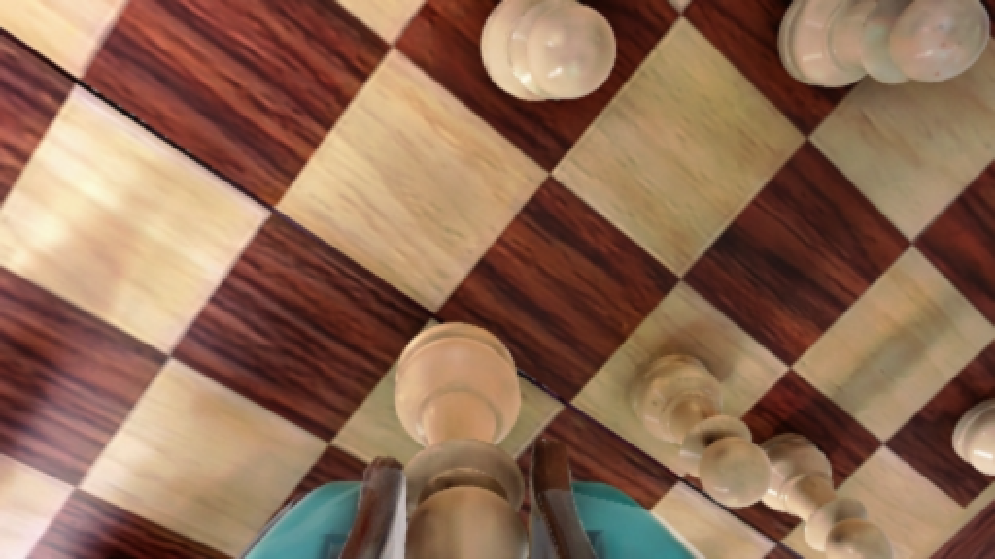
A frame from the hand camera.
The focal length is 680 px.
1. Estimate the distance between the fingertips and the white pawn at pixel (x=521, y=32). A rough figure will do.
The white pawn at pixel (x=521, y=32) is 0.05 metres away.
